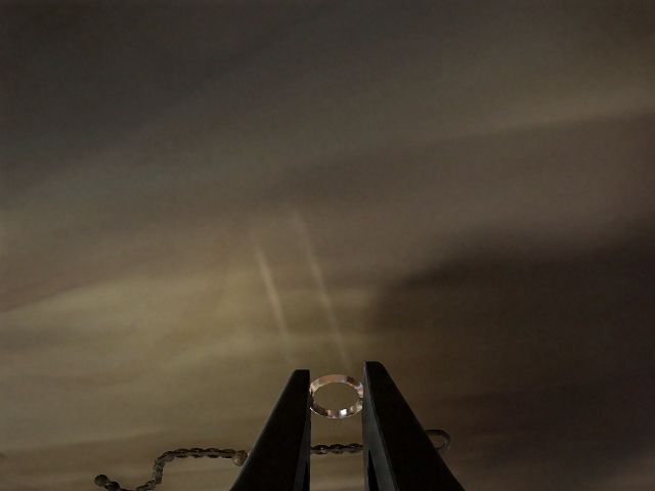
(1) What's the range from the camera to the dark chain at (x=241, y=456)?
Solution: around 15.2 centimeters
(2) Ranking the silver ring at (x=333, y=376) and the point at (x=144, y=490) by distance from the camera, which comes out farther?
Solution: the point at (x=144, y=490)
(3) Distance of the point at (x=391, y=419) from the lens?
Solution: around 6.9 centimeters
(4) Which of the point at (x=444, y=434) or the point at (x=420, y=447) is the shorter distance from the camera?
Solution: the point at (x=420, y=447)
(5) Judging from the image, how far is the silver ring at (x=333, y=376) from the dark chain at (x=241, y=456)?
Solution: around 8.1 centimeters
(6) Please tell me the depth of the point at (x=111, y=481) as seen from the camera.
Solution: around 16.4 centimeters
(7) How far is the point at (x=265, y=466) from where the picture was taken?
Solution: around 6.2 centimeters
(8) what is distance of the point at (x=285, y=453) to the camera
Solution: around 6.5 centimeters
